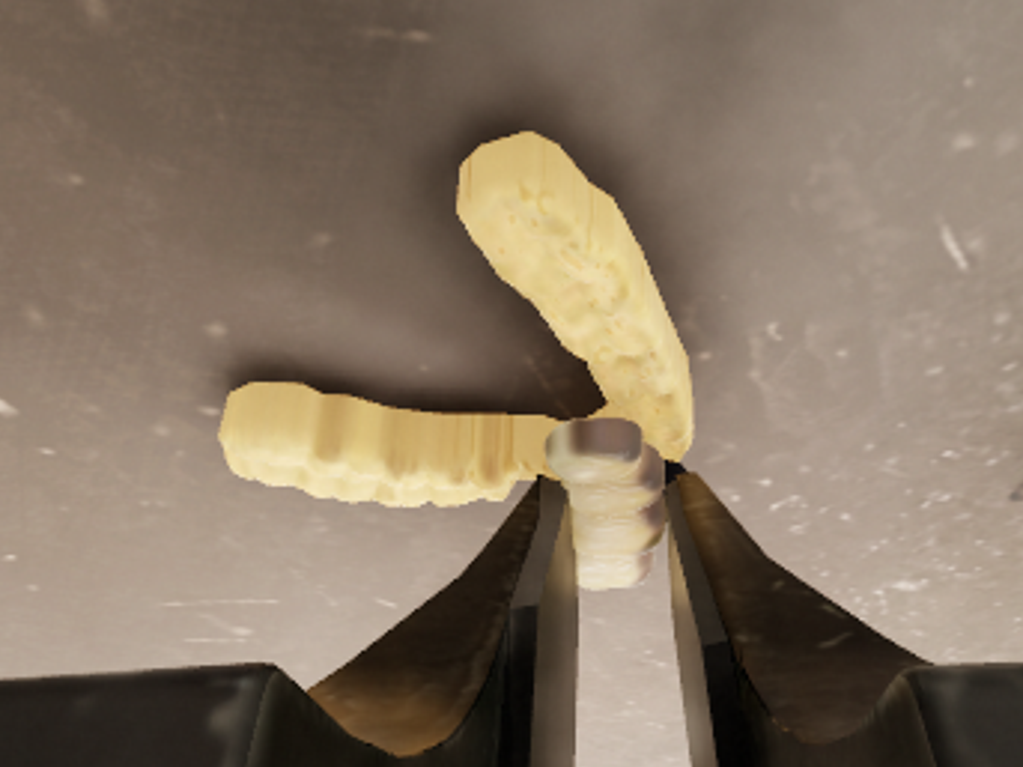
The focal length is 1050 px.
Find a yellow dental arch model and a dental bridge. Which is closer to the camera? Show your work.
Yellow dental arch model: at (556, 228), depth ~ 11.8 cm
Dental bridge: at (627, 505), depth ~ 13.9 cm
Compare the depths: 11.8 < 13.9
Answer: yellow dental arch model
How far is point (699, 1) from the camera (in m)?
0.11
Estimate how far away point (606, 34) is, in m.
0.11
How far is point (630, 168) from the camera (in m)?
0.13
